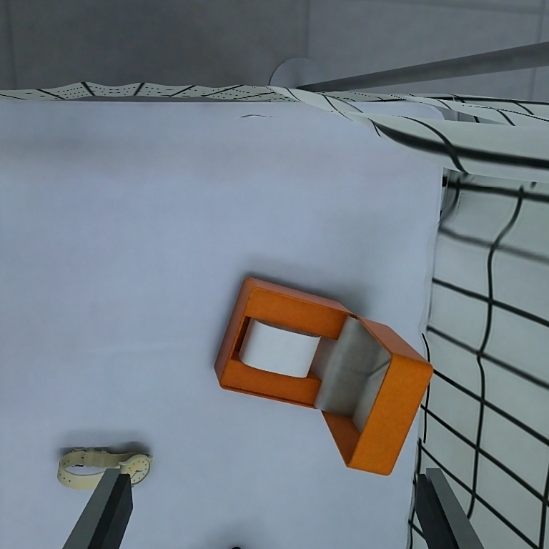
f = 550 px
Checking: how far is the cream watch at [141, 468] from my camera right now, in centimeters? 53.1 cm
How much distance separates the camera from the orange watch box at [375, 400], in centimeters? 43.4 cm
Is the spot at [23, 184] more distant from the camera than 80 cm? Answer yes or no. no
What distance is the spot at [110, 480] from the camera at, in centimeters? 15.4 cm
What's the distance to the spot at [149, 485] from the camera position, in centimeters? 56.6 cm
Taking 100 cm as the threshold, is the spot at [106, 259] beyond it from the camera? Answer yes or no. no
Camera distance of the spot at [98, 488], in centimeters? 15.1 cm
